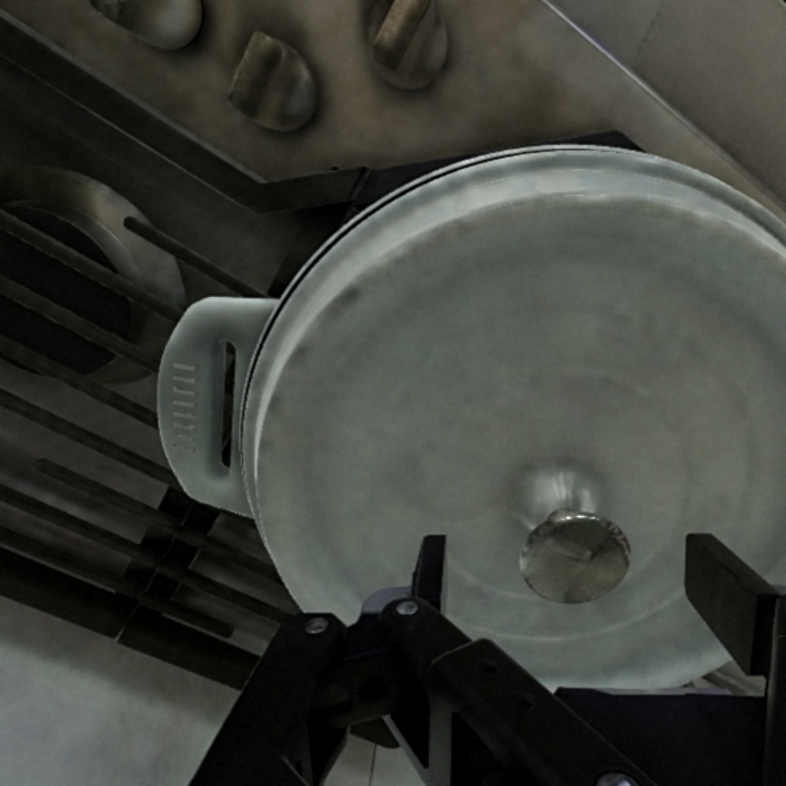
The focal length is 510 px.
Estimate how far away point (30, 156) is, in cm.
30.4
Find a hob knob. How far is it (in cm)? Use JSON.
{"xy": [407, 14], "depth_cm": 22.8}
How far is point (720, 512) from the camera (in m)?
0.199
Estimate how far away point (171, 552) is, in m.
0.367
